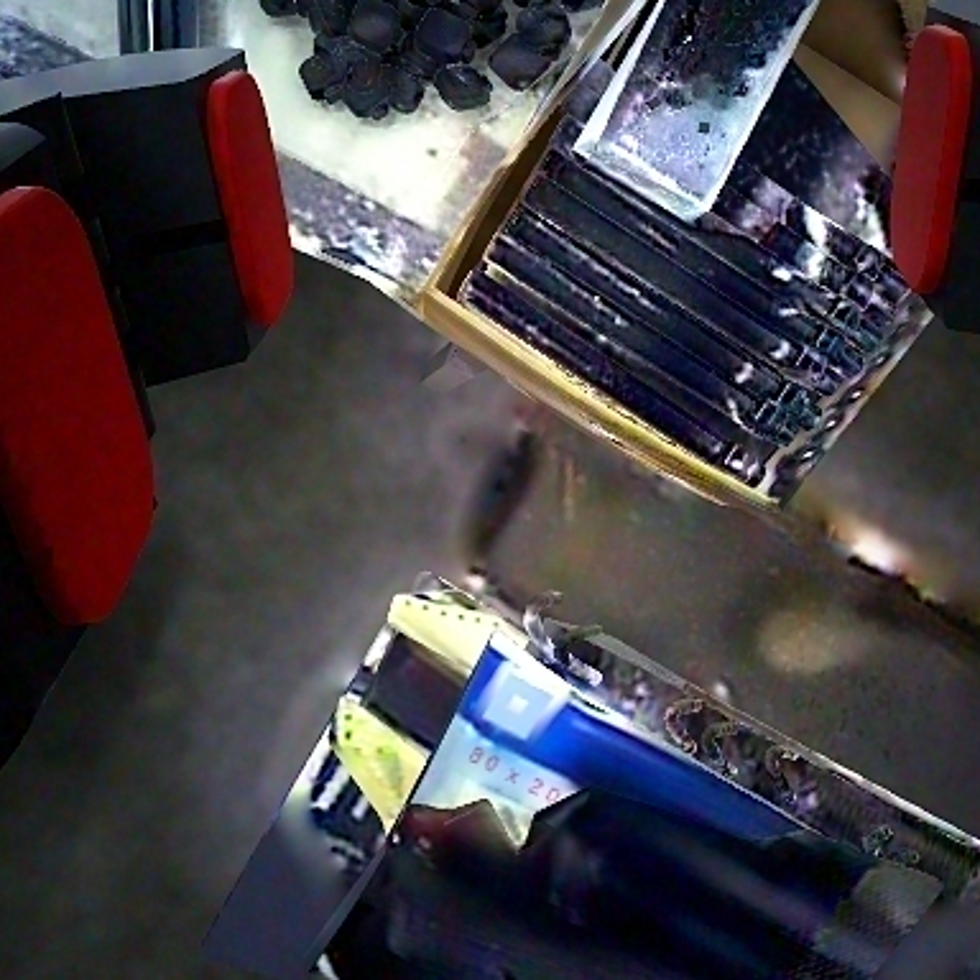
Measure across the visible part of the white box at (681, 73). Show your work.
Physical size: about 7.7 cm
Edges: (633, 48), (757, 114)
Apparent size = sqrt((757 - 633)^2 + (114 - 48)^2) = 140 px
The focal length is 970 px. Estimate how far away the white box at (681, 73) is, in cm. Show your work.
Depth = focal length * physical size / apparent size = 970 * 7.7 / 140 = 53.4 cm
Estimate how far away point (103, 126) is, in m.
0.119
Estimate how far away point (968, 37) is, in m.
0.123
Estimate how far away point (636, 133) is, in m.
0.508
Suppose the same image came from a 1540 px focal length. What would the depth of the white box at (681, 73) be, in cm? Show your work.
Depth = focal length * physical size / apparent size = 1540 * 7.7 / 140 = 84.7 cm
